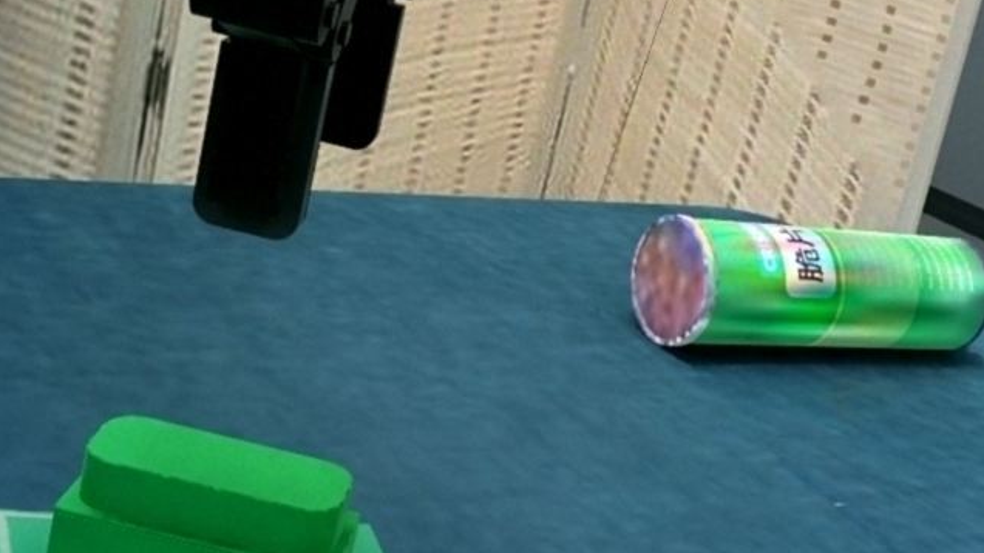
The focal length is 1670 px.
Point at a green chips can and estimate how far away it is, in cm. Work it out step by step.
Location: (827, 281)
Edges: (840, 347), (846, 230)
Size in pixels = sqrt((846 - 840)**2 + (347 - 230)**2) = 117 px
Real size ~ 6.6 cm
Depth = focal length * real size / size in pixels = 1670 * 6.6 / 117 = 94.2 cm
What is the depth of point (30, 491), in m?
0.584
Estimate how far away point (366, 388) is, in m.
0.741
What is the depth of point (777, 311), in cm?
88.4
